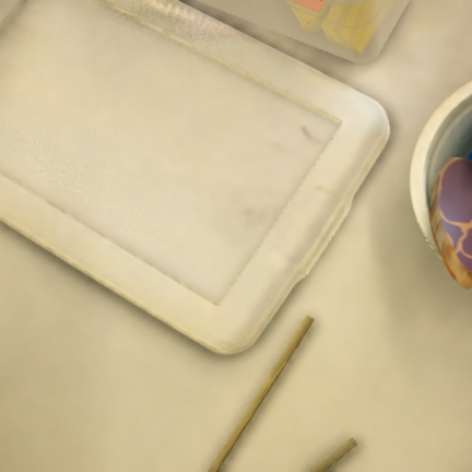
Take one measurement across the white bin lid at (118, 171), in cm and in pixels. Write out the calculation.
True size: about 20.7 cm
Opposite edges: (65, 260), (211, 17)
Size in pixels = sqrt((211 - 65)^2 + (260 - 17)^2) = 283 px
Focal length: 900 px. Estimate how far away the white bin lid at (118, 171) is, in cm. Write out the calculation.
Depth = focal length * true size / size in pixels = 900 * 20.7 / 283 = 65.8 cm
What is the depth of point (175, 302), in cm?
59.4
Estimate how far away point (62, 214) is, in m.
0.628
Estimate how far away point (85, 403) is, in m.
0.591
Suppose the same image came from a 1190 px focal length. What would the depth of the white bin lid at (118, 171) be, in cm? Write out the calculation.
Depth = focal length * true size / size in pixels = 1190 * 20.7 / 283 = 87.0 cm
